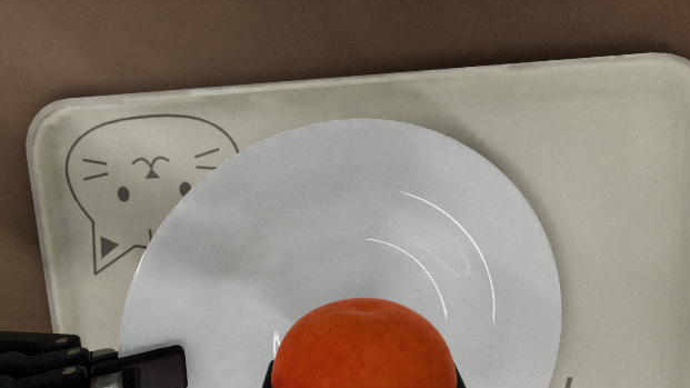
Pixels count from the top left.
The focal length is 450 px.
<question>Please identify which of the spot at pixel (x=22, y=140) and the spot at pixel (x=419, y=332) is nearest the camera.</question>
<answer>spot at pixel (x=419, y=332)</answer>
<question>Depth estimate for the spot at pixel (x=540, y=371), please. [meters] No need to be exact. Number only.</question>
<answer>0.25</answer>
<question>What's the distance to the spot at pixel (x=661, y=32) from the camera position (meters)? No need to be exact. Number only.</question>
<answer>0.24</answer>
